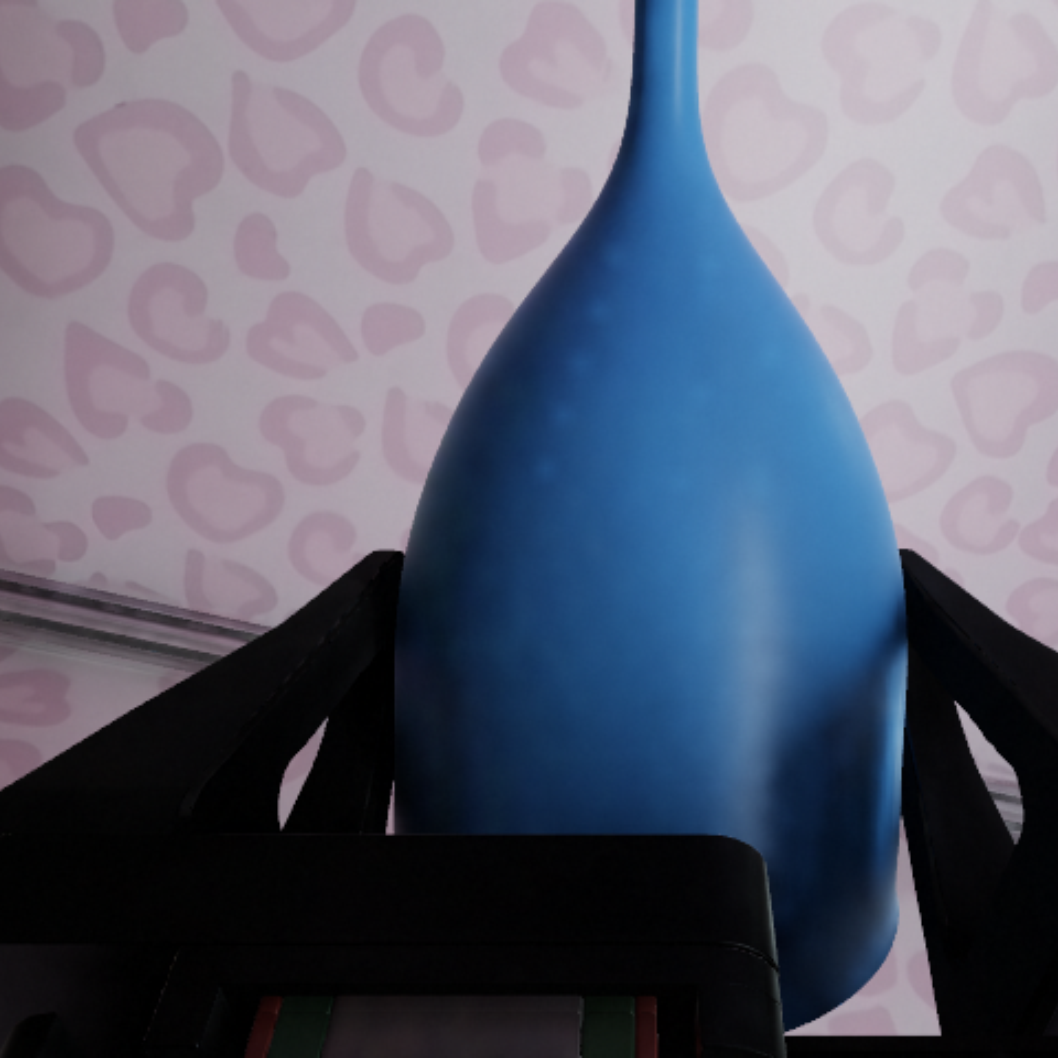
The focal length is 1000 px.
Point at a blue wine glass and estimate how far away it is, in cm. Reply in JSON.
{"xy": [591, 679], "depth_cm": 12.0}
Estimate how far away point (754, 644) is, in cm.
12.1
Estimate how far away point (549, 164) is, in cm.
56.4
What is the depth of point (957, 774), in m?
0.146
